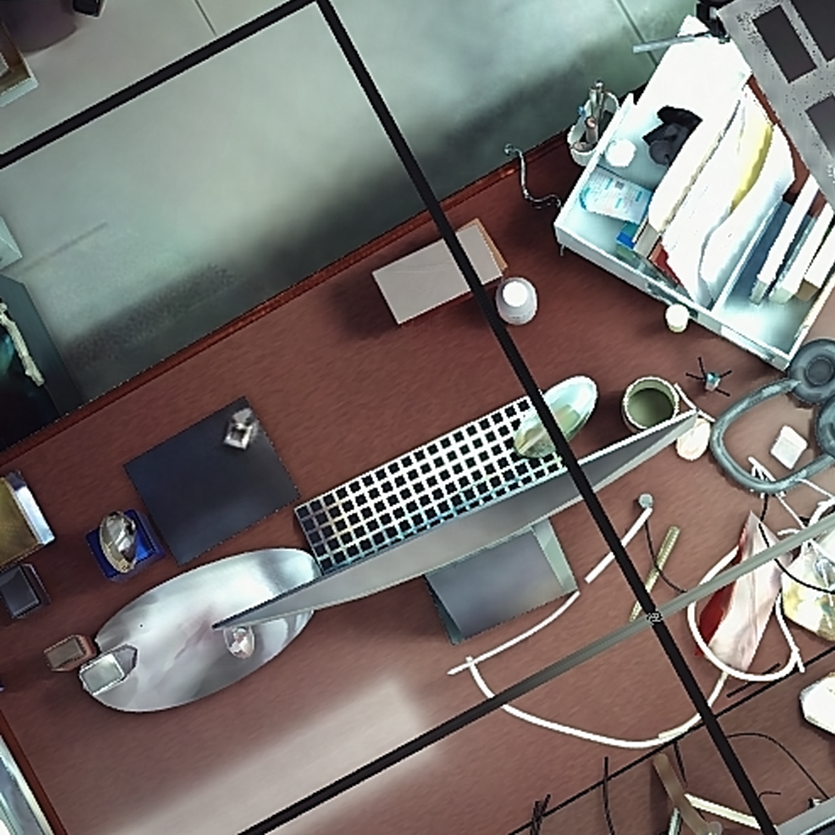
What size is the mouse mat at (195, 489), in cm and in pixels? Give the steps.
Actual size ≈ 19.2 cm
Edges: (150, 516), (272, 446)
Size in pixels = √((272 − 150)² + (516 − 446)²) = 141 px
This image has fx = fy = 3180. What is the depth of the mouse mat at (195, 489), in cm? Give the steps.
Distance = focal length × actual size / size in pixels = 3180 × 19.2 / 141 = 433.0 cm
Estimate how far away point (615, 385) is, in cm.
436.4
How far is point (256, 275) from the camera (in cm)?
517.6
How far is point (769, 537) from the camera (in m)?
4.32
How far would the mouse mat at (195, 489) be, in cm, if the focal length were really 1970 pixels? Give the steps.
Distance = focal length × actual size / size in pixels = 1970 × 19.2 / 141 = 268.3 cm
